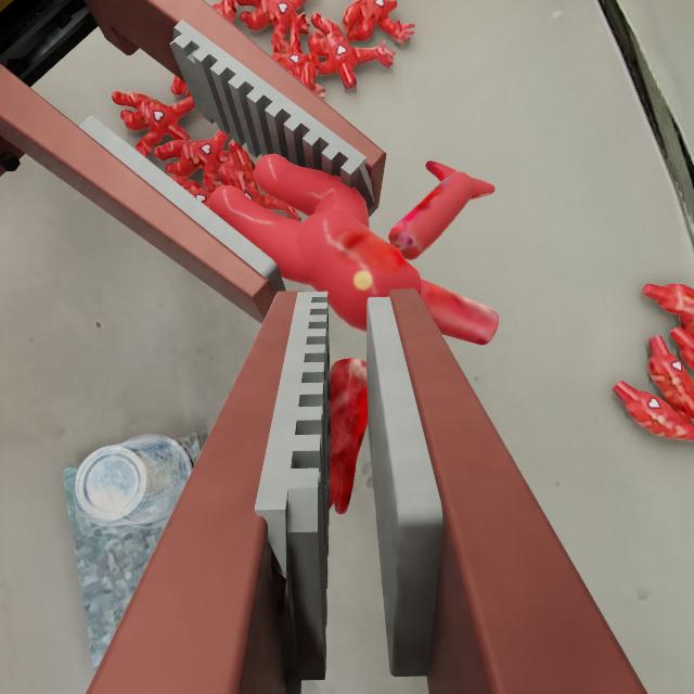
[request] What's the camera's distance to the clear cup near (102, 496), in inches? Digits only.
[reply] 7
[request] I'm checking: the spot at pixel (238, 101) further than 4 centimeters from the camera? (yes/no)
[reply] yes
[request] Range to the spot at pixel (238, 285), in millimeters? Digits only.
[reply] 78
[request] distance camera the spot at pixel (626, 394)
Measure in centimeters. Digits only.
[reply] 24
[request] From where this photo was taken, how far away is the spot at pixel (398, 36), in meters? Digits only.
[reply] 0.28
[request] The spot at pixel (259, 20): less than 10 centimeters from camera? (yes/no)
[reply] no
